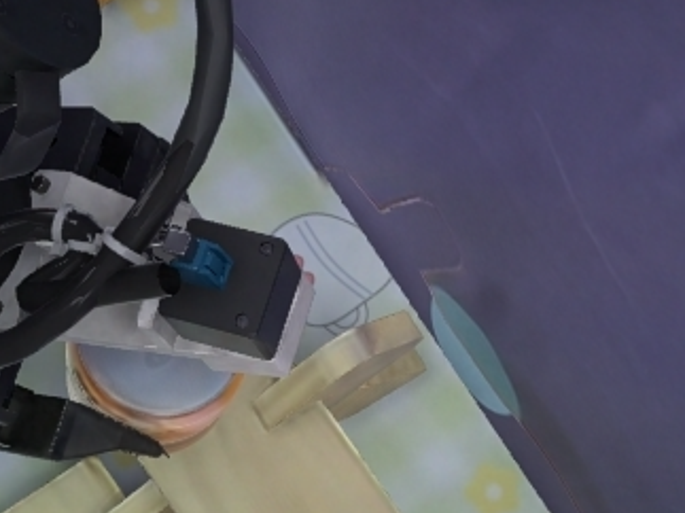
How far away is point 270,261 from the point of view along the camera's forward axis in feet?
1.323

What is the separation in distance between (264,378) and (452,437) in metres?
0.171

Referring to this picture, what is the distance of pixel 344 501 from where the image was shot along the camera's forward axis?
62.4 centimetres

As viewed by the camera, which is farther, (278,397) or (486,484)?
(486,484)

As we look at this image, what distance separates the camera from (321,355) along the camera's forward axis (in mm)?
606

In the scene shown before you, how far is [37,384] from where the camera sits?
0.753 metres

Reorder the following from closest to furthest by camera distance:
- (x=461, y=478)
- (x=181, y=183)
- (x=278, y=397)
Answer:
1. (x=181, y=183)
2. (x=278, y=397)
3. (x=461, y=478)

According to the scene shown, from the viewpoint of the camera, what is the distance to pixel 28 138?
1.198 feet

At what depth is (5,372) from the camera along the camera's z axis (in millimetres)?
436

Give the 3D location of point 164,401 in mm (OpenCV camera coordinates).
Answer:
(-60, 49, 501)

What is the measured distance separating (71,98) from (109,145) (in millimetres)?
326

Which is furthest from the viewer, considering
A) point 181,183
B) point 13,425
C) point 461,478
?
point 461,478

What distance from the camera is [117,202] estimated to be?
1.447ft

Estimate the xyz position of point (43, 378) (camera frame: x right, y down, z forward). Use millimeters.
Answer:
(-151, 62, 754)

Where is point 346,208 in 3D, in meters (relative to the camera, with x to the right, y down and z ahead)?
(0.002, -0.026, 0.797)

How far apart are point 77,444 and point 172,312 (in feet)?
0.274

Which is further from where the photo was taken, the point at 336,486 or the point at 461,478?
the point at 461,478

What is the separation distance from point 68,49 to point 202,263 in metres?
0.065

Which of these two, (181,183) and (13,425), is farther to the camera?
(13,425)

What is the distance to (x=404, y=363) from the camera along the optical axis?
745mm

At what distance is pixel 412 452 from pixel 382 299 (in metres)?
0.083

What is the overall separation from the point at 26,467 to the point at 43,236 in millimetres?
353

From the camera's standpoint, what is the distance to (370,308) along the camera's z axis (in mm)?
783
